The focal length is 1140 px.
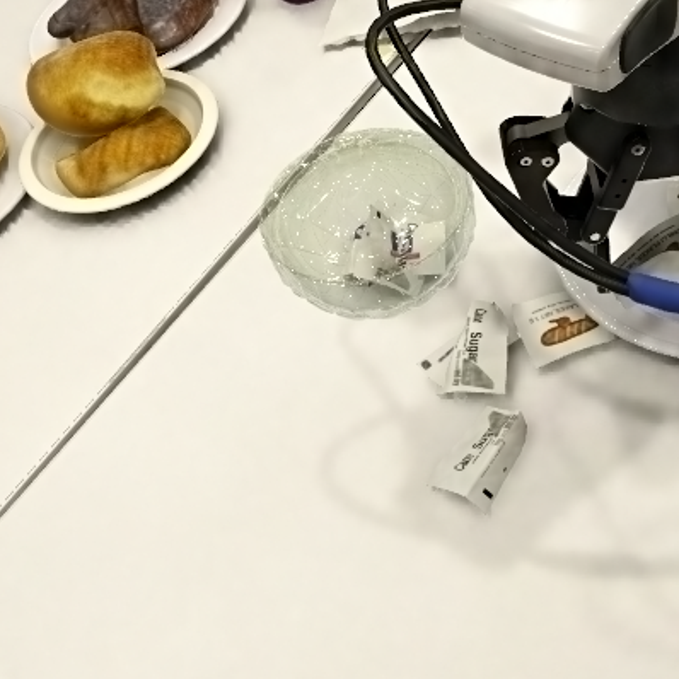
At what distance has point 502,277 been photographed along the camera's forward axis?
0.664 metres

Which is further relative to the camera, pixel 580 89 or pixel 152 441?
pixel 152 441

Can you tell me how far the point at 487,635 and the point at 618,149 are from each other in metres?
0.226

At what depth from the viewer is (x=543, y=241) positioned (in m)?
0.446

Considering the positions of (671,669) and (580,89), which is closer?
(580,89)

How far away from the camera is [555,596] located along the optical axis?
0.537 meters

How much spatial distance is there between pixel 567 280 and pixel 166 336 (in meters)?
0.241

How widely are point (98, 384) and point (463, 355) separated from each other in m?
0.220

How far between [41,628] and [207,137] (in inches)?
13.77

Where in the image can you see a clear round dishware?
[340, 232]

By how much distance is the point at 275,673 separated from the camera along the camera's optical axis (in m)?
0.545

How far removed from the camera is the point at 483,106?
30.05 inches

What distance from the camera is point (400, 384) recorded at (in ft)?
2.075

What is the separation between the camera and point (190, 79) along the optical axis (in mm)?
834

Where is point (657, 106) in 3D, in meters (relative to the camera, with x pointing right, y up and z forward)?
(0.126, 0.092, 0.446)

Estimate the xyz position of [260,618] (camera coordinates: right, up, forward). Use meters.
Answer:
(-0.038, -0.132, 0.564)

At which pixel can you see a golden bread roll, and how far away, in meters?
[127,79], 0.768 meters

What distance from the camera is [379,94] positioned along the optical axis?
79.7 cm

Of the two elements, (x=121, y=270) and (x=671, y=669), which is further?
(x=121, y=270)

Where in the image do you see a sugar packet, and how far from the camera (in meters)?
(481, 365), 0.612 meters
